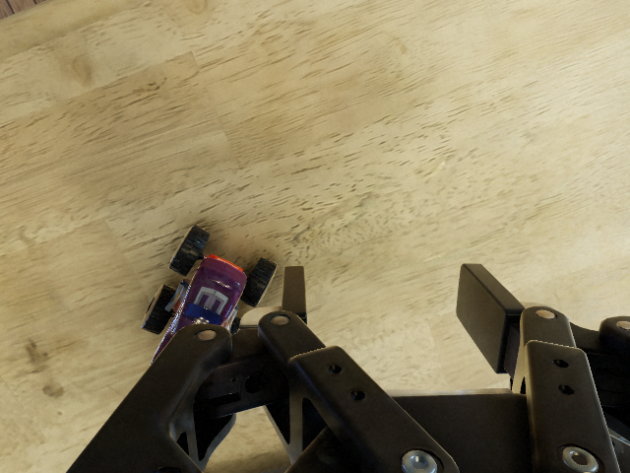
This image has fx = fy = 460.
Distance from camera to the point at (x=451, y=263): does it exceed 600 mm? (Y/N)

N

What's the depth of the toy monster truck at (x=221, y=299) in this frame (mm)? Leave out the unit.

231

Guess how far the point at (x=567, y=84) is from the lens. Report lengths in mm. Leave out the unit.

242

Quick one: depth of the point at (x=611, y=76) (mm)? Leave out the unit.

242

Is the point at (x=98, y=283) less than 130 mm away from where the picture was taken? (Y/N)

N

